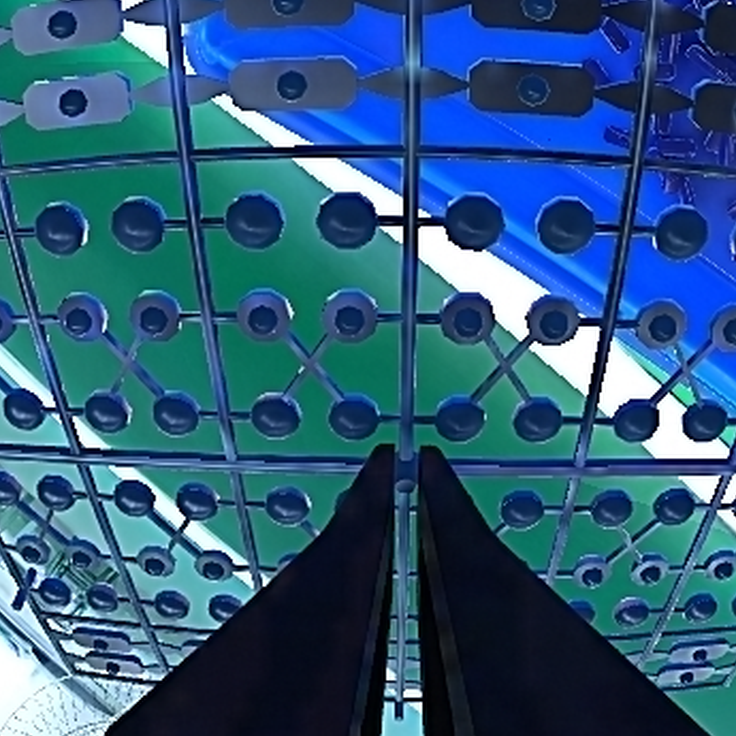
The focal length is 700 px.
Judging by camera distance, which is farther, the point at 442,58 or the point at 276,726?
the point at 442,58

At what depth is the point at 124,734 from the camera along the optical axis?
0.152 ft

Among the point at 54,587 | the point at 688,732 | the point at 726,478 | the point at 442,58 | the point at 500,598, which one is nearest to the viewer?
the point at 688,732

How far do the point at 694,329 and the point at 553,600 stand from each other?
219mm

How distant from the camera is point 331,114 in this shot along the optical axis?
0.27 meters

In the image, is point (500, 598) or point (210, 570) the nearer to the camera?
point (500, 598)

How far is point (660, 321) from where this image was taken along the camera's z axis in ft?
0.33

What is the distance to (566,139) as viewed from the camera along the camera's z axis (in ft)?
0.90

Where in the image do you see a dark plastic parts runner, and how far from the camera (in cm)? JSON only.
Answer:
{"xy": [152, 323], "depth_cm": 10.4}

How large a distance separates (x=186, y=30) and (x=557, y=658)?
280mm

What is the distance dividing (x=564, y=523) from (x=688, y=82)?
0.19m

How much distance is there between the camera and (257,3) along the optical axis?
0.08 metres

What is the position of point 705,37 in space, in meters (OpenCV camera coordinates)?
(0.044, -0.044, 0.077)

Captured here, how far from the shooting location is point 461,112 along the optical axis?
0.937 ft

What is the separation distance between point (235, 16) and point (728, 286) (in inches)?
10.00

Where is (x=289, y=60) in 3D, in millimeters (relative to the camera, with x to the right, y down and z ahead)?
(-10, -39, 83)

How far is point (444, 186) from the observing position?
0.26 m

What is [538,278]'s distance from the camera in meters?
0.25
